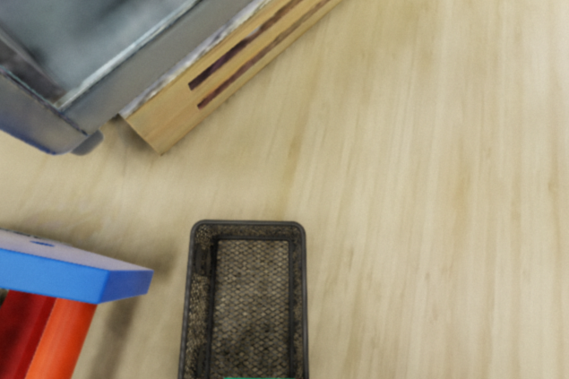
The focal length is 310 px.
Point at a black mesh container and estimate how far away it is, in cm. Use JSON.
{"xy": [298, 288], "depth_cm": 17.2}
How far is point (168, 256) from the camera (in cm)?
21.4
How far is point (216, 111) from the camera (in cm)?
24.7
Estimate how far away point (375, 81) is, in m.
0.257
